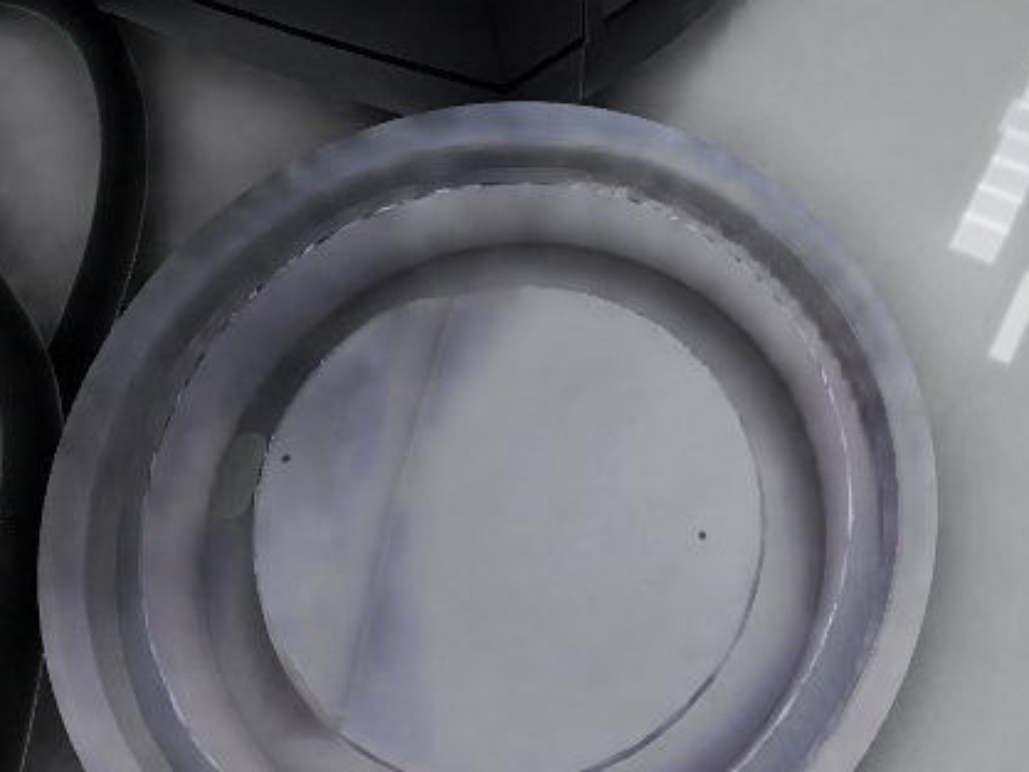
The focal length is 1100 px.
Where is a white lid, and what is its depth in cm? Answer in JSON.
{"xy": [470, 496], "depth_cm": 12.9}
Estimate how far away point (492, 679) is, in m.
0.120
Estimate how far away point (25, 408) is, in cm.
12.6
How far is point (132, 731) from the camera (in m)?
0.111
